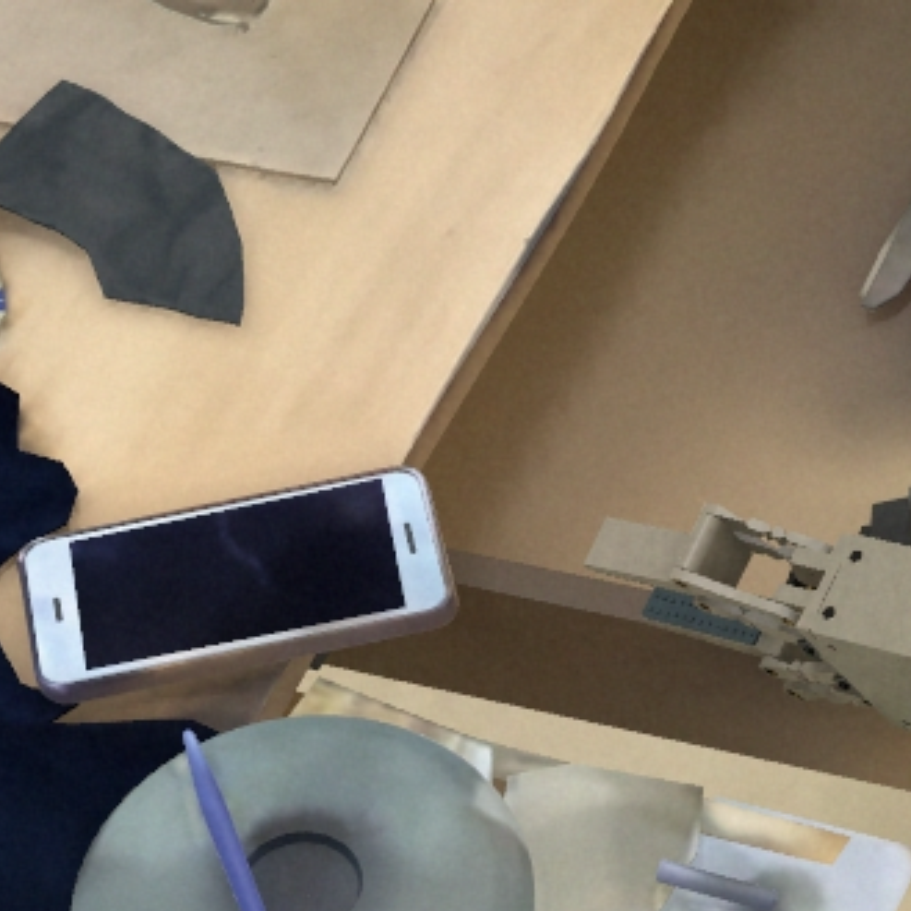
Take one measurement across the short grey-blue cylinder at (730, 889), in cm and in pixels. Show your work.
Physical span ≈ 4.5 cm
Opposite edges: (657, 869), (774, 901)
Span in pixels = √((774 - 657)² + (901 - 869)²) = 121 px
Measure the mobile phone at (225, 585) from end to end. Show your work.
Physical span ≈ 16.3 cm
Opposite edges: (27, 626), (442, 542)
Span in pixels = √((442 - 27)² + (626 - 542)²) = 423 px
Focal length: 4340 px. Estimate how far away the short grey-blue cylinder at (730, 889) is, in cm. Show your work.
Depth = focal length × physical span / span in pixels = 4340 × 4.5 / 121 = 161.4 cm
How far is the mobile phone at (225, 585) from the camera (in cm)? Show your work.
Depth = focal length × physical span / span in pixels = 4340 × 16.3 / 423 = 167.2 cm
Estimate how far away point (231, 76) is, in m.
1.90
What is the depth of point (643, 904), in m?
1.60
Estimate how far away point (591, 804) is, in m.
1.64
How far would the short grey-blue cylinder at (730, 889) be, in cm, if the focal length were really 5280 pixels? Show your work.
Depth = focal length × physical span / span in pixels = 5280 × 4.5 / 121 = 196.4 cm
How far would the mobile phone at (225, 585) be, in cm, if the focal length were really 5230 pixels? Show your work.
Depth = focal length × physical span / span in pixels = 5230 × 16.3 / 423 = 201.5 cm
